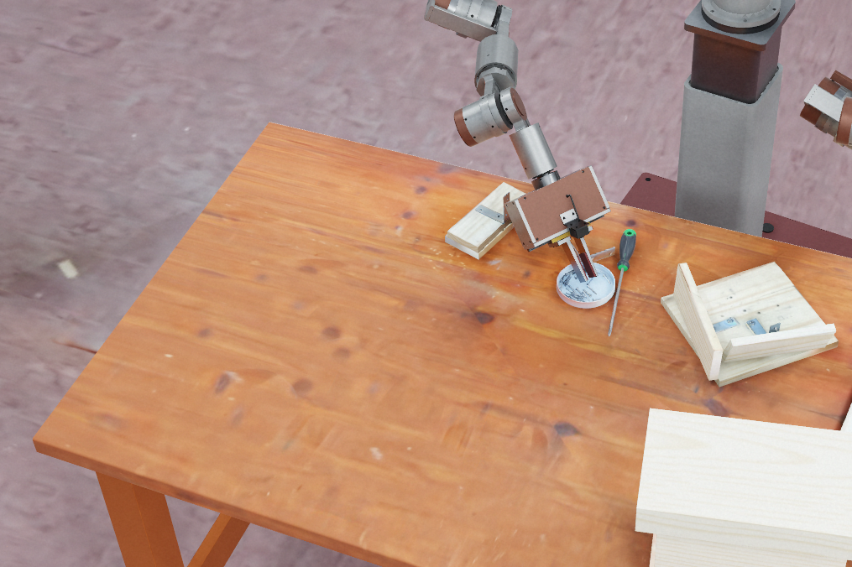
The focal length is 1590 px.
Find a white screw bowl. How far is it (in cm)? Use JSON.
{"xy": [603, 291], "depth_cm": 260.1}
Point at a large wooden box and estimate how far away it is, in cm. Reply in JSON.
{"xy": [723, 516], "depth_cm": 200.7}
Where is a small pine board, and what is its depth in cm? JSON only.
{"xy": [475, 224], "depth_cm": 269.5}
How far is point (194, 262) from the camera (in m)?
2.723
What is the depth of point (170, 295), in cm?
267.0
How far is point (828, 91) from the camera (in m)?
2.485
